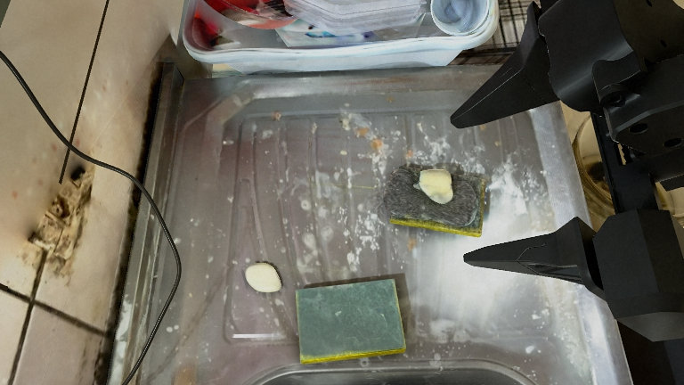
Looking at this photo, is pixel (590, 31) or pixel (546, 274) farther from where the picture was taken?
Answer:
Pixel (546, 274).
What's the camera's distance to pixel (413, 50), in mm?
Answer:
626 mm.
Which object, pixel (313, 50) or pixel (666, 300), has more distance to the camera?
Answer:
Pixel (313, 50).
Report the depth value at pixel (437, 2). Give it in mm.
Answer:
697 mm.
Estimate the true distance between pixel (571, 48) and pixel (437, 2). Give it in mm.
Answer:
543 mm.
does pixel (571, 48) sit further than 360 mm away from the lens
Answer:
No.
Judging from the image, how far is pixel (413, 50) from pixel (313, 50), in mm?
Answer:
120 mm.
